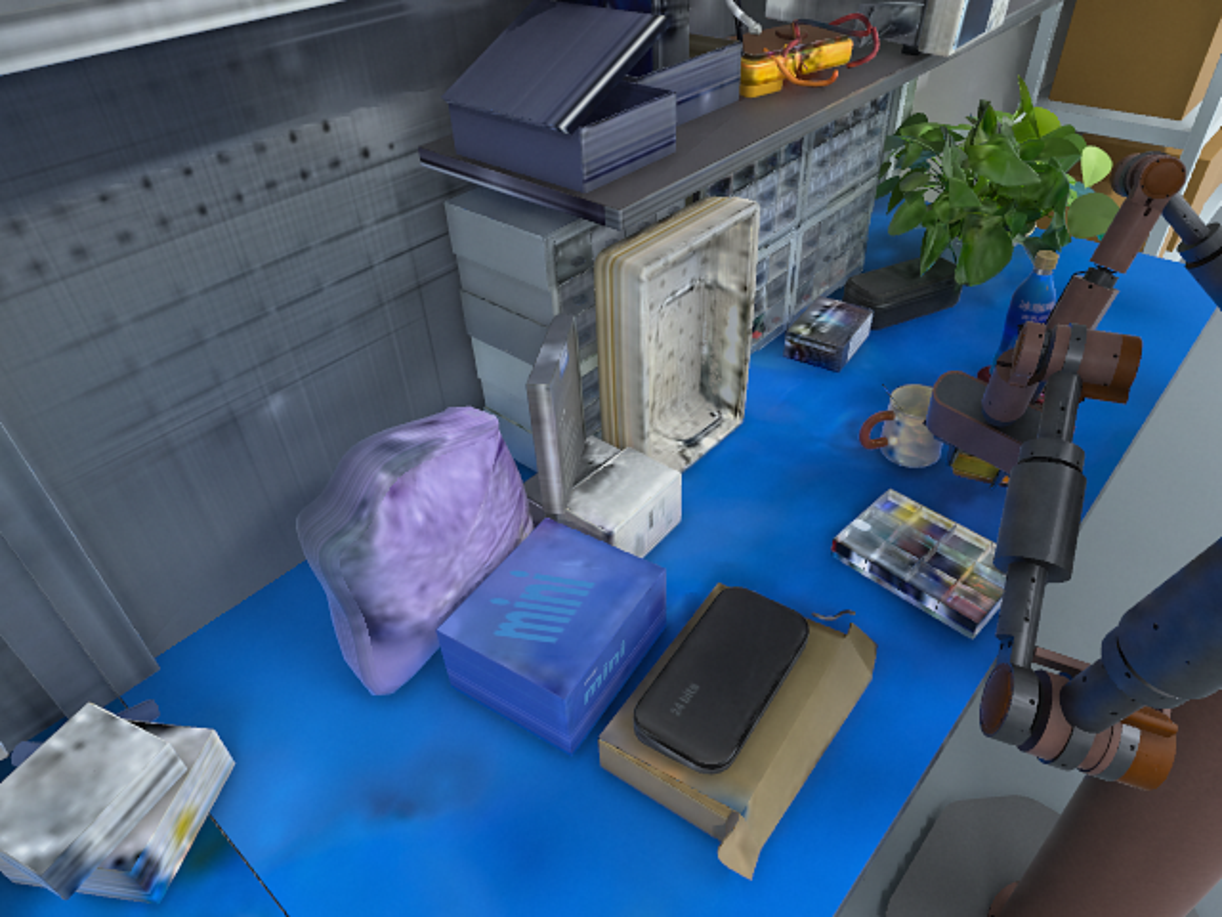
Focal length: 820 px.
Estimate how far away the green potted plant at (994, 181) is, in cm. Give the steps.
Actual span ≈ 37.3 cm
Opposite edges: (891, 219), (1089, 147)
Apparent span = √((1089 − 891)² + (219 − 147)²) = 211 px
Depth = focal length × actual span ÷ apparent span = 820 × 37.3 ÷ 211 = 145.0 cm
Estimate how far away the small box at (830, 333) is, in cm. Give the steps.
Actual span ≈ 12.6 cm
Opposite edges: (792, 322), (862, 343)
Apparent span = √((862 − 792)² + (343 − 322)²) = 73 px
Depth = focal length × actual span ÷ apparent span = 820 × 12.6 ÷ 73 = 141.5 cm
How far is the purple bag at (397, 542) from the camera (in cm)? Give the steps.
Actual span ≈ 28.0 cm
Opposite edges: (333, 624), (497, 418)
Apparent span = √((497 − 333)² + (624 − 418)²) = 263 px
Depth = focal length × actual span ÷ apparent span = 820 × 28.0 ÷ 263 = 87.3 cm
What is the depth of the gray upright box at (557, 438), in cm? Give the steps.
Actual span ≈ 21.9 cm
Opposite edges: (549, 328), (564, 513)
Apparent span = √((564 − 549)² + (513 − 328)²) = 186 px
Depth = focal length × actual span ÷ apparent span = 820 × 21.9 ÷ 186 = 96.5 cm
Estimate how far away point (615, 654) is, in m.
0.848
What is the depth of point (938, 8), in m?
1.079
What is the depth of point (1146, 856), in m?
1.000
